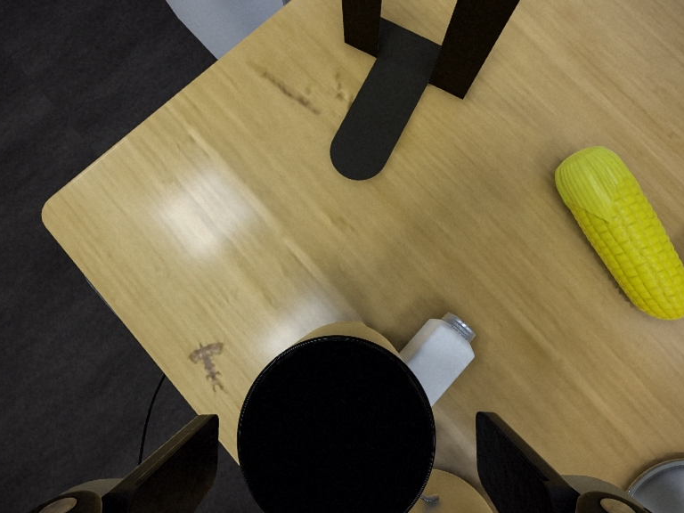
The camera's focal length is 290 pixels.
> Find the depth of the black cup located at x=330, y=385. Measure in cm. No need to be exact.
about 22 centimetres
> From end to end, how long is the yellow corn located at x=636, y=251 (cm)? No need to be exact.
about 14 centimetres
